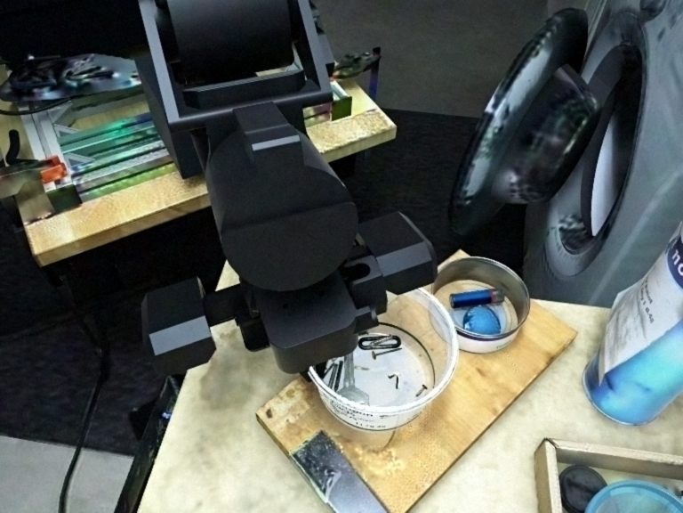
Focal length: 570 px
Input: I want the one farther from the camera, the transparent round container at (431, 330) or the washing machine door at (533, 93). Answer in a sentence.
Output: That's the washing machine door.
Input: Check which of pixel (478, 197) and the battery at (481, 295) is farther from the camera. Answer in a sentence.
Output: The farther one is pixel (478, 197).
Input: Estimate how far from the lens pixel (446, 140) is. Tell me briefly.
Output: About 210.4 centimetres from the camera.
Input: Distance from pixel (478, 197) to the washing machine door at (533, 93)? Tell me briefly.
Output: About 22.9 centimetres, straight-line.
